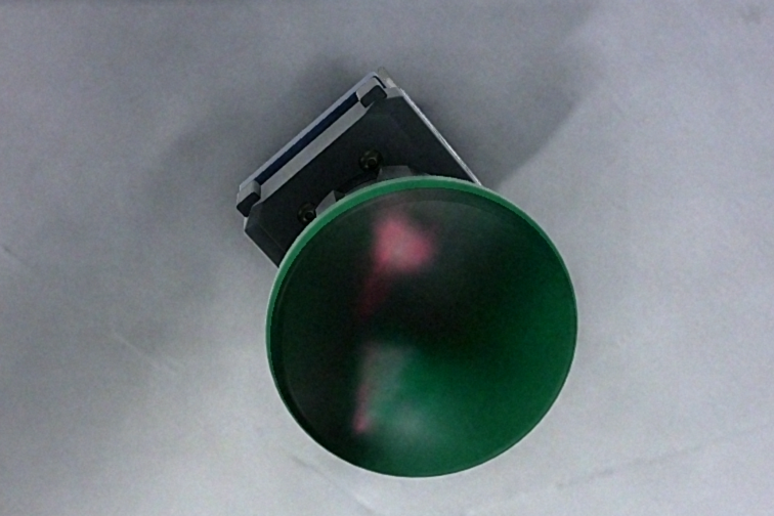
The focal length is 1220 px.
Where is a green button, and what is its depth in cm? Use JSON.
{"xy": [399, 243], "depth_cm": 14.4}
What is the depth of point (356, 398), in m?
0.150
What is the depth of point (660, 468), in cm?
25.3
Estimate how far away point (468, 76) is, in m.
0.221
